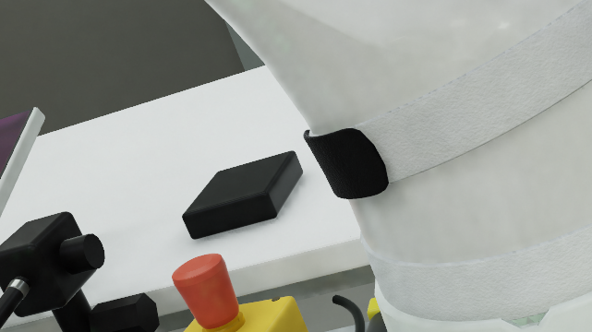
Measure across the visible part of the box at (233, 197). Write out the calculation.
Physical size ≈ 10.6 cm
Endpoints: (183, 212), (299, 179)
Size in the image = √((299 − 183)² + (212 − 179)²) = 121 px
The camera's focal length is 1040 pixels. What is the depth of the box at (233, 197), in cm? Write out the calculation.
Distance = focal length × physical size / size in the image = 1040 × 10.6 / 121 = 91.1 cm
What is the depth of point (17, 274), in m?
0.72
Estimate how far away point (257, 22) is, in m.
0.31
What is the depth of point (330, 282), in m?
0.83
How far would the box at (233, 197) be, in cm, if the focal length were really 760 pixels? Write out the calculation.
Distance = focal length × physical size / size in the image = 760 × 10.6 / 121 = 66.6 cm
